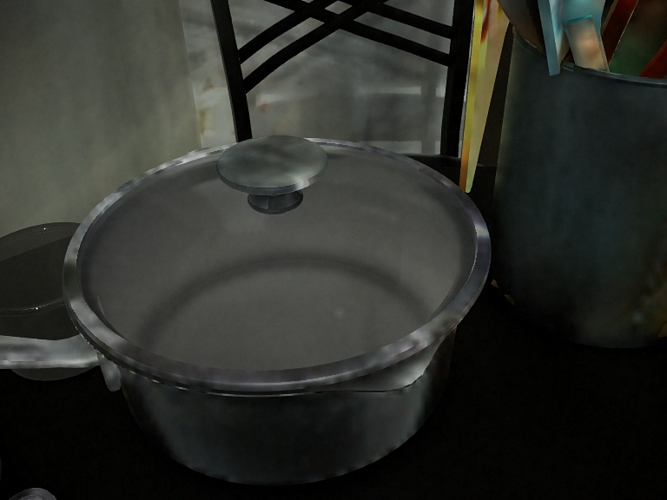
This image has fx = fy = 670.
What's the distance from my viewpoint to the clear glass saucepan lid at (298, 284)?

About 11 inches.

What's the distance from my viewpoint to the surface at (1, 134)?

About 32 inches.

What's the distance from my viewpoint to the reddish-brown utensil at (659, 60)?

About 15 inches.

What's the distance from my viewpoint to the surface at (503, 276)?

About 16 inches.

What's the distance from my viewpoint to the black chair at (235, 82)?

About 42 inches.

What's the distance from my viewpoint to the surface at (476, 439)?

About 13 inches.

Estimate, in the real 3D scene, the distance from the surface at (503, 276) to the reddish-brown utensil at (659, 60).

About 6 inches.

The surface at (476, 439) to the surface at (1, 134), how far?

About 28 inches.

